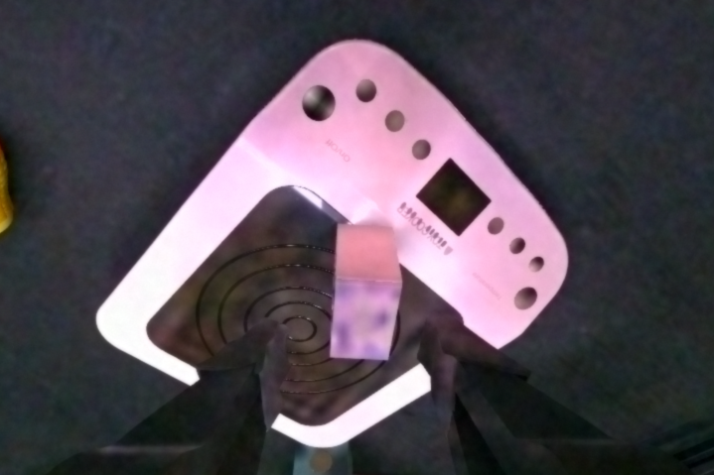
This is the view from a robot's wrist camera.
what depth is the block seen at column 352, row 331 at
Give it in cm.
Roughly 15.3 cm.
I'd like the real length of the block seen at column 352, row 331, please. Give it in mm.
Roughly 50 mm.
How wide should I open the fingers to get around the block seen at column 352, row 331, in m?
Roughly 0.023 m.
